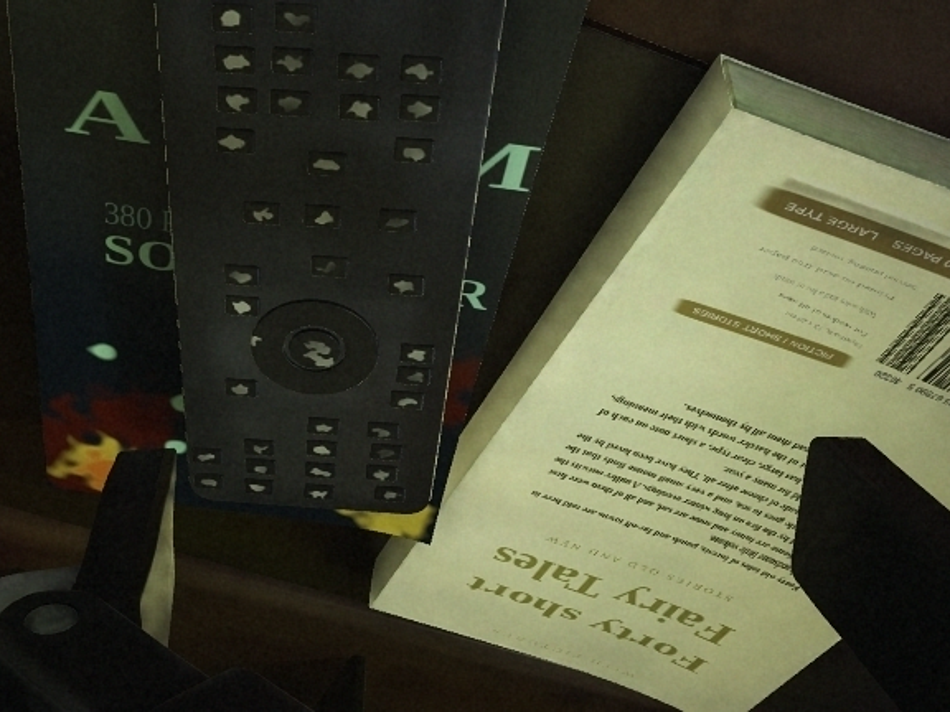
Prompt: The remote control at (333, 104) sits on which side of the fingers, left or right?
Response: It's left for the remote control at (333, 104).

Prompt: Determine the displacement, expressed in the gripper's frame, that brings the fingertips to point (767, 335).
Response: It's 8.7 centimeters right, 1.6 centimeters down and 10.1 centimeters forward in the gripper's frame.

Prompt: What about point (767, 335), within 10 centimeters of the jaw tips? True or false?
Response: False

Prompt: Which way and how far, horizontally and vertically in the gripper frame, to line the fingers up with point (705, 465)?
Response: Shift 8.4 centimeters right and 6.0 centimeters down.

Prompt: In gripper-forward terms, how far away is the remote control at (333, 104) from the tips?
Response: Looks like 5.3 centimeters.

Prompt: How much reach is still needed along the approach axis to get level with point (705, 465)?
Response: 12.1 centimeters more.

